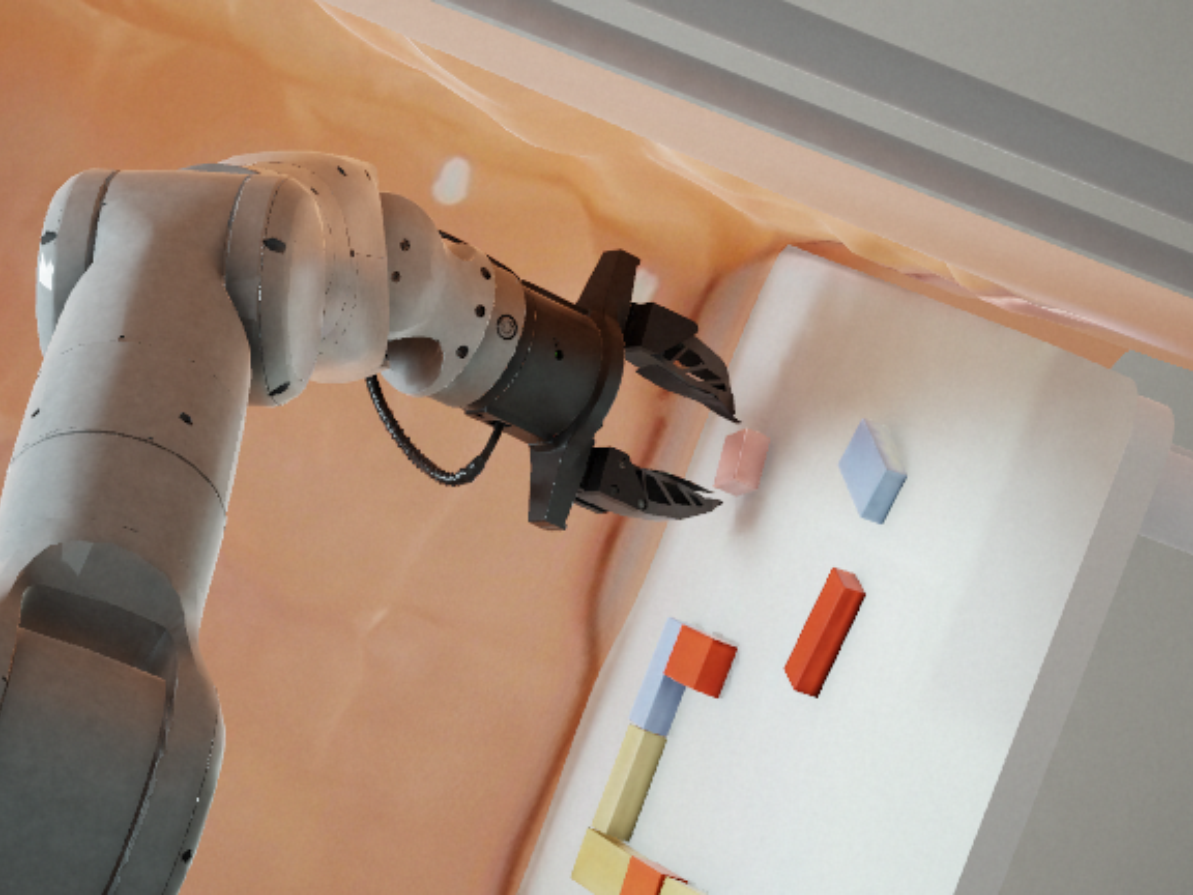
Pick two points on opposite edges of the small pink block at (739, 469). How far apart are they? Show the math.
Physical size: about 3.8 cm
Edge pixels: (733, 495), (750, 429)
Size in pixels = sqrt((750 - 733)^2 + (495 - 429)^2) = 68 px
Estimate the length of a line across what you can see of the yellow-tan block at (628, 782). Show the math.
Physical size: about 5.7 cm
Edge pixels: (609, 834), (648, 731)
Size in pixels = sqrt((648 - 609)^2 + (834 - 731)^2) = 110 px
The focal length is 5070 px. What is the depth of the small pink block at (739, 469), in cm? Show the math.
Depth = focal length * physical size / size in pixels = 5070 * 3.8 / 68 = 283.3 cm
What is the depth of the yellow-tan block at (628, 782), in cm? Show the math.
Depth = focal length * physical size / size in pixels = 5070 * 5.7 / 110 = 262.7 cm
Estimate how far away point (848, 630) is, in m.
2.44
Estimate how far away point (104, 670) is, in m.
1.99
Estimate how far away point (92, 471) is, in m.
2.06
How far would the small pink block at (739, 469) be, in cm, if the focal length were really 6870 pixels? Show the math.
Depth = focal length * physical size / size in pixels = 6870 * 3.8 / 68 = 383.9 cm
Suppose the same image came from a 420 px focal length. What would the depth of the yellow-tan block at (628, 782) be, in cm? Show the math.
Depth = focal length * physical size / size in pixels = 420 * 5.7 / 110 = 21.8 cm
